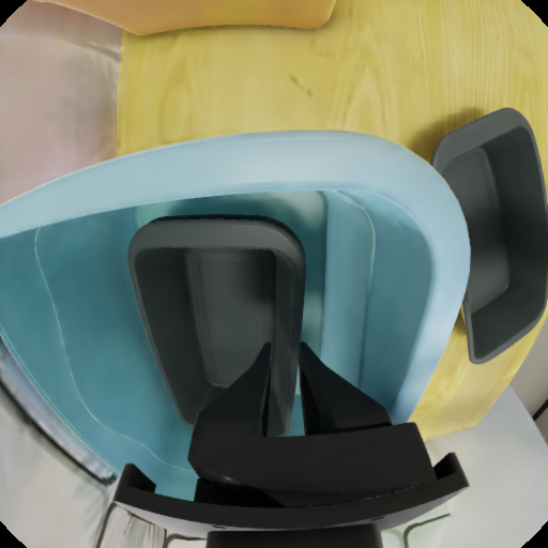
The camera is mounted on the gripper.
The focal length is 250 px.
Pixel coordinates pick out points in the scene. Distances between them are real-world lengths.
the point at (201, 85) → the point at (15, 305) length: 215 millimeters.
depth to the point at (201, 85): 170 millimeters.
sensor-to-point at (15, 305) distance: 92 millimeters.
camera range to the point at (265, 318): 246 millimeters.
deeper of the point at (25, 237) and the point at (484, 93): The point at (484, 93).
